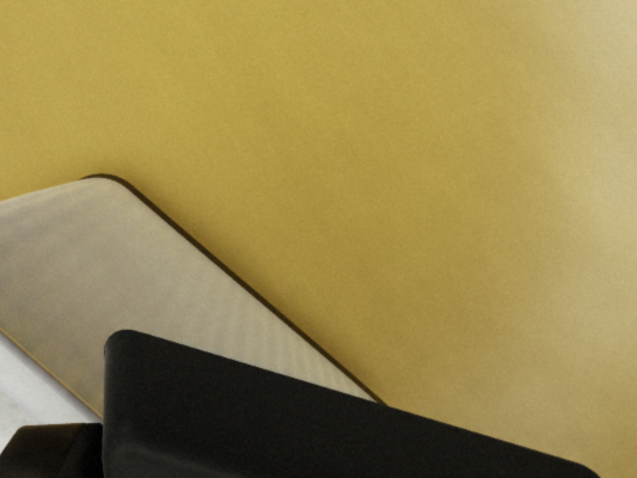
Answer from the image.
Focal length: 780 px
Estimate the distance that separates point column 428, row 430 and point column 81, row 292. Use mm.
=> Approx. 96 millimeters.
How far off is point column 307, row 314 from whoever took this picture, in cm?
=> Approx. 27.1 centimeters.
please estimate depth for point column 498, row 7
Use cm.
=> Approx. 24.9 centimeters.
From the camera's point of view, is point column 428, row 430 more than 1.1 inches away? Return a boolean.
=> True
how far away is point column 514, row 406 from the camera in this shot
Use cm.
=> Approx. 28.4 centimeters.
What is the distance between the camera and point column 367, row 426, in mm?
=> Approx. 66 millimeters.
